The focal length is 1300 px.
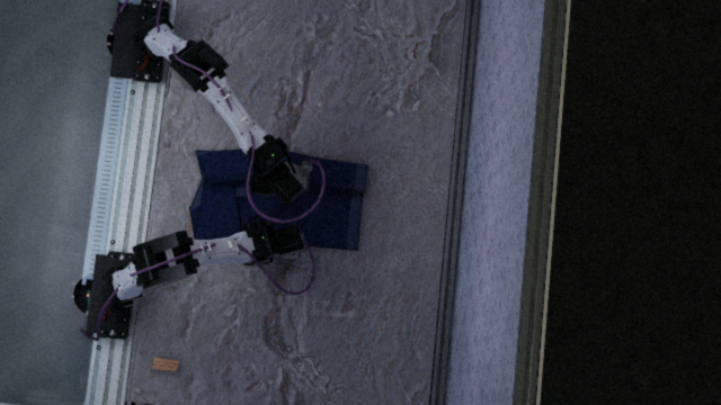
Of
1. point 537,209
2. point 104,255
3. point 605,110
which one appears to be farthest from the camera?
point 605,110

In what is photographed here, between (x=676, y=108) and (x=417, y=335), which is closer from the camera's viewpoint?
(x=417, y=335)

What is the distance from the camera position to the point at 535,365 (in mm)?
2061

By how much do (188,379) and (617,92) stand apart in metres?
1.730

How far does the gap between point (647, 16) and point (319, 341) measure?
5.526 ft

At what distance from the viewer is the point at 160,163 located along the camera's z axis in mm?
3075

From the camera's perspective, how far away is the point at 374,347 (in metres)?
3.045

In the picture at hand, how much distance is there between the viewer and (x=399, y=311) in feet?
10.048

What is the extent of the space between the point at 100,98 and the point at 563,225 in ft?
5.005

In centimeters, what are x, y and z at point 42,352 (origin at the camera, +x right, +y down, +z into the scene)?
(-73.2, 34.6, 298.2)

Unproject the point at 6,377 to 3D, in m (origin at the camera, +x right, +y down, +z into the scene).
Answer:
(-0.811, 0.401, 2.967)

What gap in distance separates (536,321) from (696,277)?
2.000 meters

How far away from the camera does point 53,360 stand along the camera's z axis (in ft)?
9.781

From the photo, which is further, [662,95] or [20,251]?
[662,95]

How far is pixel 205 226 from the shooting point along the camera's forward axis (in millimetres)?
3050

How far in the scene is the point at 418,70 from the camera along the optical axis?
124.37 inches

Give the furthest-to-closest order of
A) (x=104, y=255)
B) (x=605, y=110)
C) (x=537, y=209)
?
(x=605, y=110) → (x=104, y=255) → (x=537, y=209)

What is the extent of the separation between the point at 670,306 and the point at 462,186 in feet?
3.622

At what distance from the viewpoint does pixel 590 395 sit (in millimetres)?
3849

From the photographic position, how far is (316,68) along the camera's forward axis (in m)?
3.140

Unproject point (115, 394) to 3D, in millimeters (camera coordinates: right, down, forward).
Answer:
(-564, 442, 2984)

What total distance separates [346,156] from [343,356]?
476 millimetres

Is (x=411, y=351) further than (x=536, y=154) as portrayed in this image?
Yes
